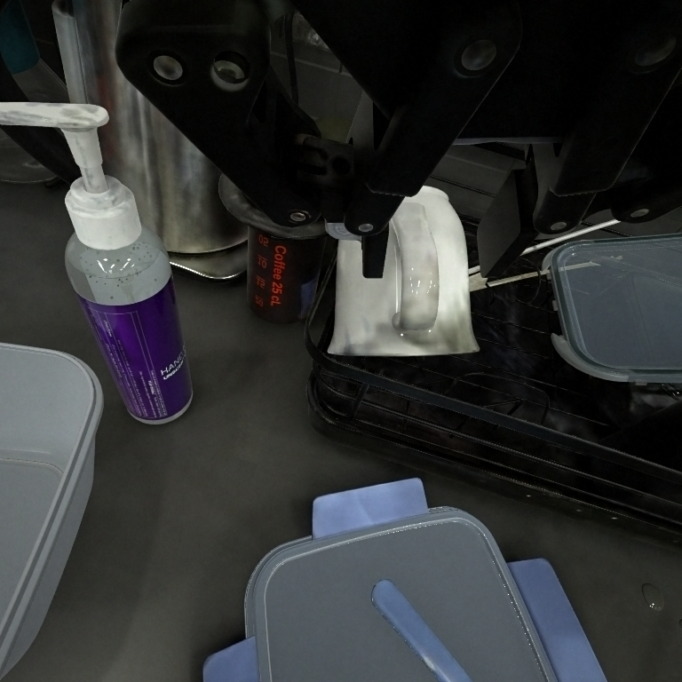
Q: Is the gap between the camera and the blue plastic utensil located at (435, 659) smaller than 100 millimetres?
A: no
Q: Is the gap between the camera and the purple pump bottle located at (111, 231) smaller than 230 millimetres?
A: yes
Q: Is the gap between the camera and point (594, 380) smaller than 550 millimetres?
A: yes
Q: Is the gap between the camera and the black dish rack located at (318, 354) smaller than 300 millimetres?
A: yes
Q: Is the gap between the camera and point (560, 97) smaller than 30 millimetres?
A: no
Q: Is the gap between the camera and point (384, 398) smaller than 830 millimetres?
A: yes
